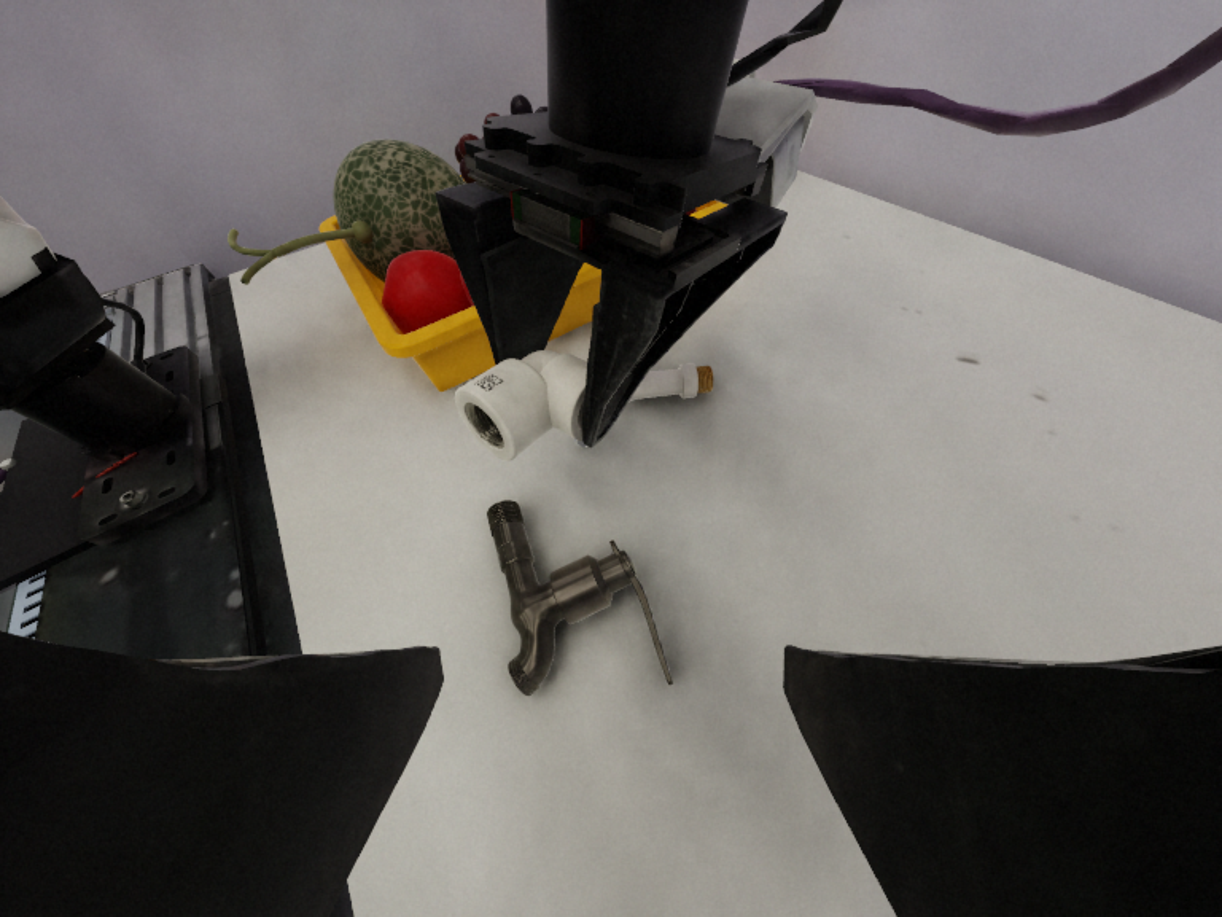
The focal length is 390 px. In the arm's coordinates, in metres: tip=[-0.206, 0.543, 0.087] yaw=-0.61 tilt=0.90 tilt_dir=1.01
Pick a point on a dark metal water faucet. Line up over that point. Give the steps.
Dark metal water faucet: at (592, 585)
Spot straight below the gripper: (626, 686)
Gap right in the picture ≈ -0.015 m
Gap up in the picture ≈ 0.043 m
Picture right, in the arm's axes = (cos(yaw), sin(yaw)) = (cos(-0.61), sin(-0.61)) = (0.820, -0.573)
Picture up, in the arm's axes = (-sin(yaw), cos(yaw)) = (0.573, 0.820)
Move = gap right × picture right + gap up × picture up = -0.015 × (0.820, -0.573) + 0.043 × (0.573, 0.820) = (0.012, 0.044) m
Target = tip + move = (-0.206, 0.543) + (0.012, 0.044) = (-0.194, 0.587) m
Distance to move = √(0.012² + 0.044²) = 0.046 m
Lined up before the move (within 0.02 m)? 0.046 ≥ 0.02, so no
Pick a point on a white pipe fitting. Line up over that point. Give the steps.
White pipe fitting: at (533, 397)
Spot straight below the gripper: (626, 686)
Gap right in the picture ≈ -0.033 m
Gap up in the picture ≈ 0.096 m
Picture right, in the arm's axes = (cos(yaw), sin(yaw)) = (cos(-0.61), sin(-0.61)) = (0.820, -0.573)
Picture up, in the arm's axes = (-sin(yaw), cos(yaw)) = (0.573, 0.820)
Move = gap right × picture right + gap up × picture up = -0.033 × (0.820, -0.573) + 0.096 × (0.573, 0.820) = (0.028, 0.098) m
Target = tip + move = (-0.206, 0.543) + (0.028, 0.098) = (-0.178, 0.641) m
Distance to move = √(0.028² + 0.098²) = 0.102 m
Lined up before the move (within 0.02 m)? 0.102 ≥ 0.02, so no
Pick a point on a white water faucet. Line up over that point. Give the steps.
White water faucet: at (689, 373)
Spot straight below the gripper: (626, 686)
Gap right in the picture ≈ 0.052 m
Gap up in the picture ≈ 0.198 m
Picture right, in the arm's axes = (cos(yaw), sin(yaw)) = (cos(-0.61), sin(-0.61)) = (0.820, -0.573)
Picture up, in the arm's axes = (-sin(yaw), cos(yaw)) = (0.573, 0.820)
Move = gap right × picture right + gap up × picture up = 0.052 × (0.820, -0.573) + 0.198 × (0.573, 0.820) = (0.156, 0.133) m
Target = tip + move = (-0.206, 0.543) + (0.156, 0.133) = (-0.050, 0.676) m
Distance to move = √(0.156² + 0.133²) = 0.205 m
Lined up before the move (within 0.02 m)? 0.205 ≥ 0.02, so no
